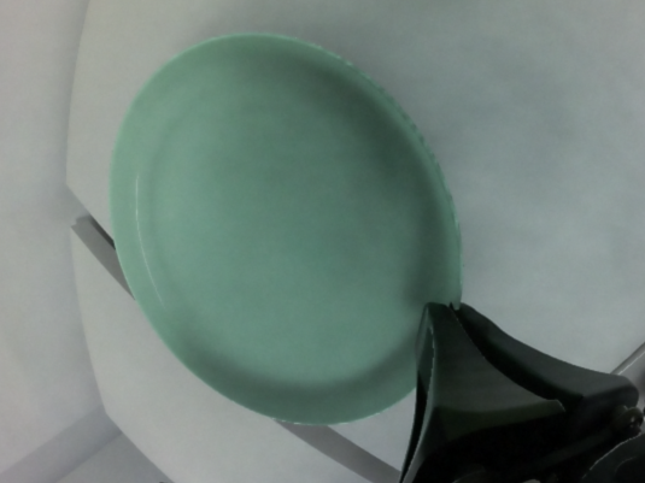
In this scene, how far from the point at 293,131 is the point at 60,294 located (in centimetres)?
56.5

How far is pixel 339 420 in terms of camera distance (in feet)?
0.48

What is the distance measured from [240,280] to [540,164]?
0.521 ft

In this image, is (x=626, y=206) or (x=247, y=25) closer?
(x=626, y=206)

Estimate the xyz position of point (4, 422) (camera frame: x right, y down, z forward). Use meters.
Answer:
(-0.652, 0.376, 0.406)

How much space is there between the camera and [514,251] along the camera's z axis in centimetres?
15.7

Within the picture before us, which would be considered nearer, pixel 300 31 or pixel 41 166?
pixel 300 31

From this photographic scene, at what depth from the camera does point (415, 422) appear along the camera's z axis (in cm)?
8.9

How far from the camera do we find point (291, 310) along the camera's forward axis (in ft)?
0.52

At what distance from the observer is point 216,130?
0.14 m

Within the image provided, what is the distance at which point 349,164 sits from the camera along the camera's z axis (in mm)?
123

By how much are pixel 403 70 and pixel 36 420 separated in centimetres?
91.8

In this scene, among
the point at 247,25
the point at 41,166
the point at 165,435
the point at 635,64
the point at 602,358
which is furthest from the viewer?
the point at 165,435

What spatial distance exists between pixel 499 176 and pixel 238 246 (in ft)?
0.43

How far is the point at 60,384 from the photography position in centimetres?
54.4

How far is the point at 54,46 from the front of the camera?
0.25 m

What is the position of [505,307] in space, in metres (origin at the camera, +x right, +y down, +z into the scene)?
(0.102, 0.037, 0.168)
